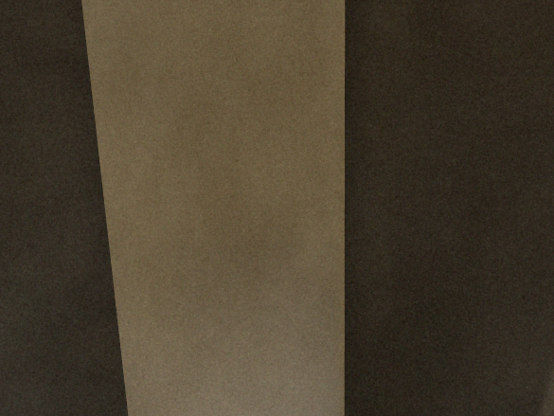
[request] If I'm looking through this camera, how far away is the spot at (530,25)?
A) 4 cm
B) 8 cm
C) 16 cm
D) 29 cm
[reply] C) 16 cm
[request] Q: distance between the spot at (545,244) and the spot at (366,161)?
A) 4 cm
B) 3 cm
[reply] A) 4 cm
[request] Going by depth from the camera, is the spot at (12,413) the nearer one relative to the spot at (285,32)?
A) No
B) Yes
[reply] A) No
